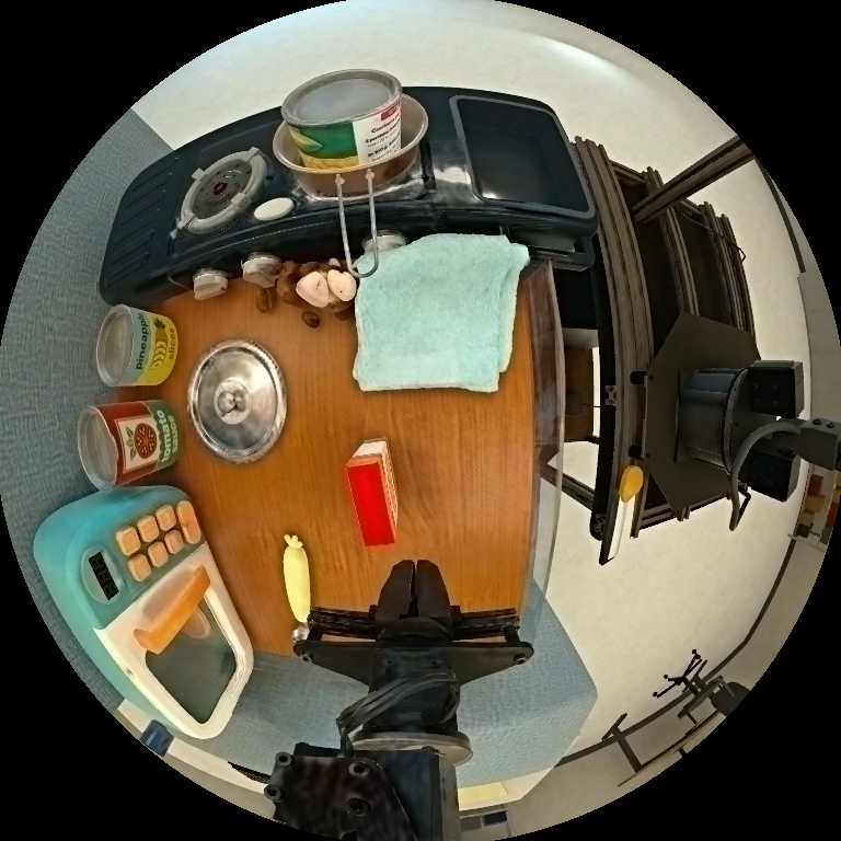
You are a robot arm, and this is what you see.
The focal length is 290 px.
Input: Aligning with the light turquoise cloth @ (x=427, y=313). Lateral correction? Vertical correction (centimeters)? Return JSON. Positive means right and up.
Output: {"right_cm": 0.7, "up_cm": 15.9}
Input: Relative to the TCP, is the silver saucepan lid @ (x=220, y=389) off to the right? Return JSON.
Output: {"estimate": false}
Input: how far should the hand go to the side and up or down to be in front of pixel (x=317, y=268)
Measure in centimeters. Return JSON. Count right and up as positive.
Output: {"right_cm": -6.9, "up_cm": 19.3}
